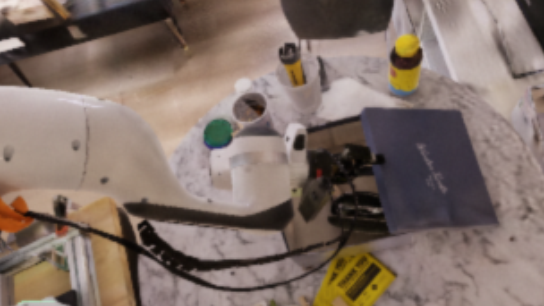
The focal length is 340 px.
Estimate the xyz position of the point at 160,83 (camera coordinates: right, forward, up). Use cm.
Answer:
(-66.5, 230.8, 41.5)

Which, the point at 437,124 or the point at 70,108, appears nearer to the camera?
the point at 70,108

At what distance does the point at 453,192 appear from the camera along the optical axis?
71.1cm

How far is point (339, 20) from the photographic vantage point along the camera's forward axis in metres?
1.371

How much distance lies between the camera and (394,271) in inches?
28.85

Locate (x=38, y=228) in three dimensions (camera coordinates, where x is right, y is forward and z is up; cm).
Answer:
(-58.2, 94.7, -20.0)

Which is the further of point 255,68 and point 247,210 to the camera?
point 255,68

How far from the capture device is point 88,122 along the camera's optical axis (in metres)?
0.394

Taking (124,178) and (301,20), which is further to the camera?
(301,20)

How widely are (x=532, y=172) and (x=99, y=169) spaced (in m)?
0.887

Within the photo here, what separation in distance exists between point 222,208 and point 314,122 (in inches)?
21.69

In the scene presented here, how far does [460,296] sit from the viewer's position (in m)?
0.668

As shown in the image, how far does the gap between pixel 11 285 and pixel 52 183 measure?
2.491ft

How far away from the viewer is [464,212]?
0.686 metres

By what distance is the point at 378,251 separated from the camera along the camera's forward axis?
764 millimetres

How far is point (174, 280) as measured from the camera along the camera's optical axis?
0.880m

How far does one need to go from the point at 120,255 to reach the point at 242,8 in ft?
6.406
